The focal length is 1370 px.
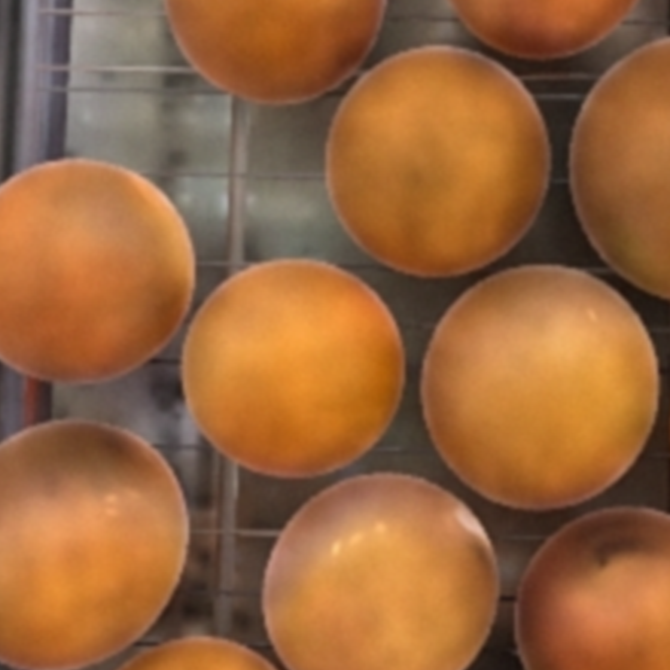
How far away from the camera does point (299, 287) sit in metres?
0.216

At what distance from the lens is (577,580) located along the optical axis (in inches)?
8.31

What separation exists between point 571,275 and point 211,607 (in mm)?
93

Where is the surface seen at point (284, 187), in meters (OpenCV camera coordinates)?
(-0.009, -0.028, 0.256)

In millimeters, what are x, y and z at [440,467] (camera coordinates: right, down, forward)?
(19, 24, 252)

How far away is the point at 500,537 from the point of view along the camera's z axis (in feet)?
0.794

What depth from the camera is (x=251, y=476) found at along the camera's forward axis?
25.5cm

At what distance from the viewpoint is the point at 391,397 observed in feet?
0.726

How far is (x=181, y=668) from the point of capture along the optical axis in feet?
0.716

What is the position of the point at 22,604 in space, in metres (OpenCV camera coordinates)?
(-0.046, 0.040, 0.211)

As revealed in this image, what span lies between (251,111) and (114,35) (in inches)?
1.18

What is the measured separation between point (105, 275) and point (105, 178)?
17 mm

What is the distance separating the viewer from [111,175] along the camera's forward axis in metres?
0.224

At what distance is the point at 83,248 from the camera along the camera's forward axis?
215mm

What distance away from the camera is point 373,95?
21.4cm
